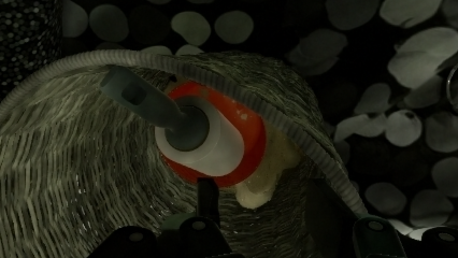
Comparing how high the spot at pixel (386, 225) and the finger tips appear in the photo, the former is lower.
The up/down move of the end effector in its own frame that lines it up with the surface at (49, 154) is 3.7 cm down.
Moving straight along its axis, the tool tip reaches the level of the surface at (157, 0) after 29.9 cm.
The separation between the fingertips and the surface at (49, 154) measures 21.9 cm.
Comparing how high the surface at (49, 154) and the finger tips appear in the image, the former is higher.
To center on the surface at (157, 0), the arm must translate left.
